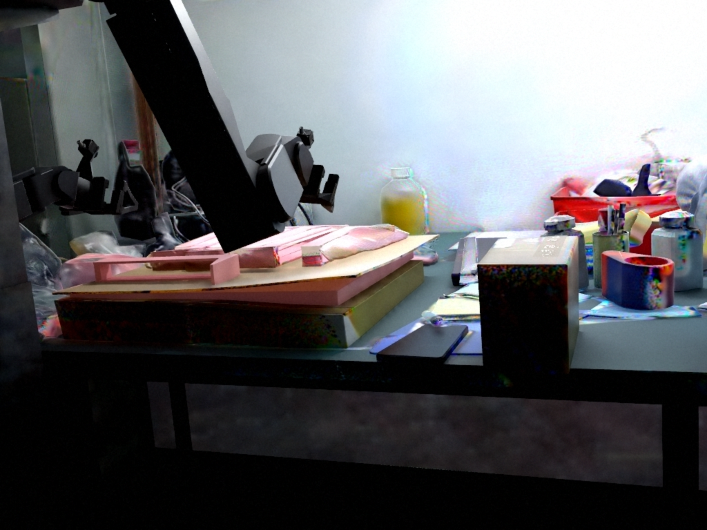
Q1. Does the flat dark grey slab near <419, 344> lie farther from the camera than the large tan cardboard sheet near <328, 270>?
A1. No

Q2. Going by depth from the camera, is the flat box near <207, 326> the nearer one relative to the brown cardboard box near <531, 284>?
A2. No

Q3. is the camera less than 0.75 m away from the flat light blue sheet near <676, 311>
A3. No

Q4. Estimate depth: the spot at pixel <391, 303>. Give it in meters.
A4. 1.46 m

